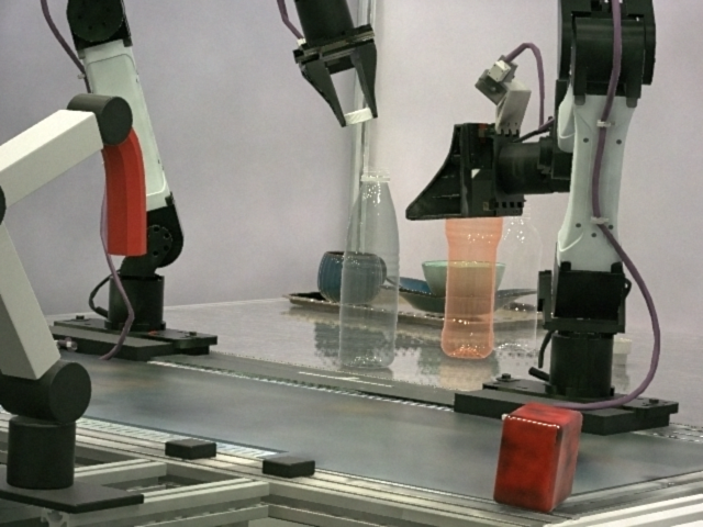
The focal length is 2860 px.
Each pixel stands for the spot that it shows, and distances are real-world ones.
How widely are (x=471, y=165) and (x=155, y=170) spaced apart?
1.237ft

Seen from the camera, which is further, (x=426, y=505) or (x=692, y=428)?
(x=692, y=428)

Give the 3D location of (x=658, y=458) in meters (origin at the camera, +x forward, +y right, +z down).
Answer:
(2.634, 0.283, 0.180)

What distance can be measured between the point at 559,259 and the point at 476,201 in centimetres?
34.1

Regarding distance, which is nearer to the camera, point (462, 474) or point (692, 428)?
point (462, 474)

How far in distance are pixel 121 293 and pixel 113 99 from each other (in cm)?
81.9

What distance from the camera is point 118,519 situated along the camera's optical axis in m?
2.273

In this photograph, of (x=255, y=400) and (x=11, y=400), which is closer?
(x=11, y=400)

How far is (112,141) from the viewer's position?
7.506ft

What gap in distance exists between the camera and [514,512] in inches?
91.44

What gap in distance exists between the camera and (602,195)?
9.212 ft

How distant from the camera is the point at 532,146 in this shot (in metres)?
3.077

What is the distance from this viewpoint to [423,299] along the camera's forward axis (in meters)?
3.677

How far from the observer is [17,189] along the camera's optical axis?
7.247 feet

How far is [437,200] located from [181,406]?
17.42 inches

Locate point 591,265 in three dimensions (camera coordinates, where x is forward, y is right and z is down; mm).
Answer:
(2845, 239, 2)

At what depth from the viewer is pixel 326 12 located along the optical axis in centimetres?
319.7
